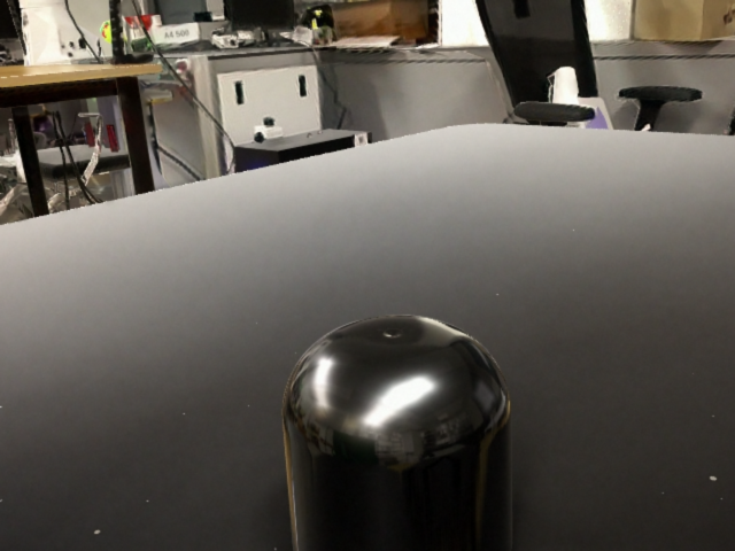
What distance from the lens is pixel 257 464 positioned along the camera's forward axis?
20.5 centimetres

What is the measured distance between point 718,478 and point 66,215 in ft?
1.514

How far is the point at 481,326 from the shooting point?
0.950ft

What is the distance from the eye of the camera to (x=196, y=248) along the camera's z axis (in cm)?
41.8

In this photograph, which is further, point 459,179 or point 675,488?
point 459,179

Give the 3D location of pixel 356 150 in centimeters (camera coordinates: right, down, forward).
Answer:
(-1.1, -12.5, 72.2)

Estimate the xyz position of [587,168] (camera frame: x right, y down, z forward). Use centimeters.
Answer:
(17.7, -8.7, 58.0)

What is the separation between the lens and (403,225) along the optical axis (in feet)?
1.452

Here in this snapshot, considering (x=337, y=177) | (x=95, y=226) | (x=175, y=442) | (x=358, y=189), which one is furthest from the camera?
(x=337, y=177)

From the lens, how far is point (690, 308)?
29.6cm

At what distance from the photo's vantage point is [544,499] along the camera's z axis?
0.183 meters

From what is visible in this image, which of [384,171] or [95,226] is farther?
[384,171]

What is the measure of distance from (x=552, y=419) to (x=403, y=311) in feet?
0.336

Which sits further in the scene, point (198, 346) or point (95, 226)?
point (95, 226)

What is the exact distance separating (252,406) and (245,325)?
0.072 metres

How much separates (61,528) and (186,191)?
0.421 metres

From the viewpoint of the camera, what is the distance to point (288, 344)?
0.282 meters

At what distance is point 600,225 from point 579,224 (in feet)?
0.038

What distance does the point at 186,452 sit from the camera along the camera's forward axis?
0.213 m

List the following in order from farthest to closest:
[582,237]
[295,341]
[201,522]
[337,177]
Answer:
[337,177] > [582,237] > [295,341] > [201,522]

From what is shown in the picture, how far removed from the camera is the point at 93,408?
0.793ft

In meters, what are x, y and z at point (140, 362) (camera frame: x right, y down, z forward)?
(-0.087, 0.033, 0.274)

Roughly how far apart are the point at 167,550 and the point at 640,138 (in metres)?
0.650
